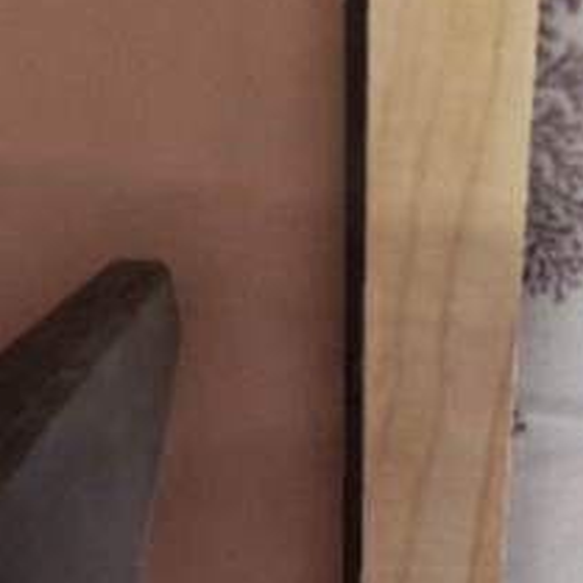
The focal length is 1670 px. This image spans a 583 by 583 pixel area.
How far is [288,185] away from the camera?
0.16 meters

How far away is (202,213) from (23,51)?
0.02 metres

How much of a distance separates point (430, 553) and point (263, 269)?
0.04 meters

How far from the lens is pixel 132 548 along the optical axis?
0.14m

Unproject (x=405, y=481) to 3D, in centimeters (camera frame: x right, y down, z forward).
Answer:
(1.2, 2.0, 17.4)

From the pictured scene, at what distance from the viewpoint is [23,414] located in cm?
11.1

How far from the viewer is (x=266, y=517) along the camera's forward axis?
185 millimetres

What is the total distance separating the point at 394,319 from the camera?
0.16 metres

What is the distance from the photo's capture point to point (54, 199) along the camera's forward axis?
0.17 metres

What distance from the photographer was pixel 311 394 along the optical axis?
176 mm

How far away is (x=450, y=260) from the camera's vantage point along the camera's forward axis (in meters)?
0.16

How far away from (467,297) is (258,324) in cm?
2.3

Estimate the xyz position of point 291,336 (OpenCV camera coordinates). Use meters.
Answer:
(0.000, 0.005, 0.172)

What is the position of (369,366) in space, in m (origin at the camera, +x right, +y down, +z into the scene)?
(0.008, 0.008, 0.167)

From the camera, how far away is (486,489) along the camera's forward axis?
0.569 feet
